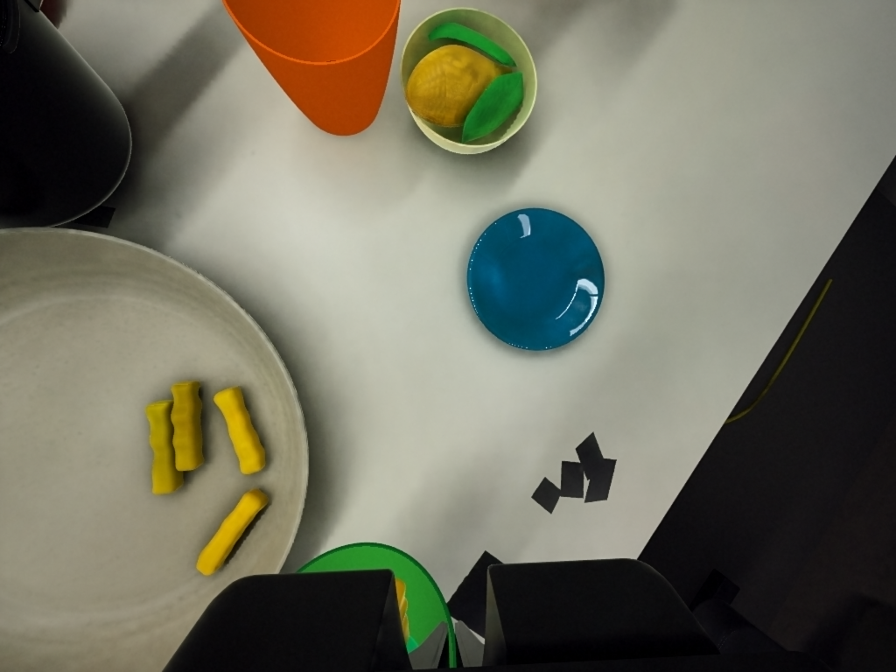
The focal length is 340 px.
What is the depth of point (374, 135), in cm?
23.2
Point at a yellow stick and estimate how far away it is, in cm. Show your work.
Pixel: (158, 415)
Endpoints: (160, 400), (168, 493)
Apparent size = √((168 - 160)² + (493 - 400)²) = 93 px
Real size ≈ 5.4 cm
Distance from the camera = focal length × real size / apparent size = 340 × 5.4 / 93 = 19.7 cm
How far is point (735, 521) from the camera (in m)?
1.149
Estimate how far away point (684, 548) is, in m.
1.124
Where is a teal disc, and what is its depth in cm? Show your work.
Pixel: (537, 279)
Endpoints: (535, 208), (535, 350)
Apparent size = 350 - 208 = 142 px
Real size ≈ 9.8 cm
Distance from the camera = focal length × real size / apparent size = 340 × 9.8 / 142 = 23.5 cm
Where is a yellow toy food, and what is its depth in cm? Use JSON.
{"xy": [460, 74], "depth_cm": 18.2}
